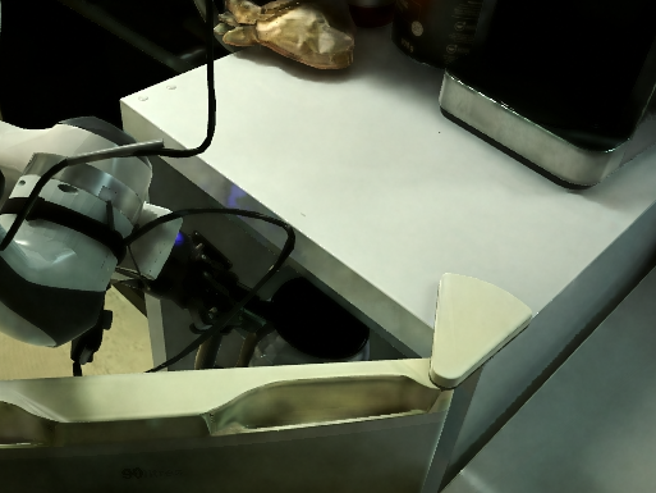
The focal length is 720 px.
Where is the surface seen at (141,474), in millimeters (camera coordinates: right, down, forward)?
(-140, 170, 535)

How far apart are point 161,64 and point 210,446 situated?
1.32m

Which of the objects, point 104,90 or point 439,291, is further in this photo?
point 104,90

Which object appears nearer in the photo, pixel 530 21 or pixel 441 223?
pixel 441 223

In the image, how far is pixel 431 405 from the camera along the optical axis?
542 millimetres

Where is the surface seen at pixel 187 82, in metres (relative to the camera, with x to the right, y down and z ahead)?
(-0.159, -0.186, 0.804)

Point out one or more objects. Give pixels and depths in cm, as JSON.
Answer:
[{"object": "crumpled bag", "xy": [284, 21], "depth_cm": 81.9}]

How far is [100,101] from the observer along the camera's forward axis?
1.90m

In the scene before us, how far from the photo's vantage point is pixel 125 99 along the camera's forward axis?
770 mm

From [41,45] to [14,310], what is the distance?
1.38 meters

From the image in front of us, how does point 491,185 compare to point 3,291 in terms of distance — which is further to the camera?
point 491,185

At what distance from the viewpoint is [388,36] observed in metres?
0.92

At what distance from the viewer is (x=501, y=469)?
63.5 centimetres

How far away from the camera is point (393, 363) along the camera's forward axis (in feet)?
1.79

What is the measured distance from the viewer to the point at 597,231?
67.5 centimetres

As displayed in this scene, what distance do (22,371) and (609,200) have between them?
4.091ft

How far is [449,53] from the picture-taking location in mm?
851

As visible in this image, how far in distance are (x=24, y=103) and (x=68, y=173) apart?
1351 mm
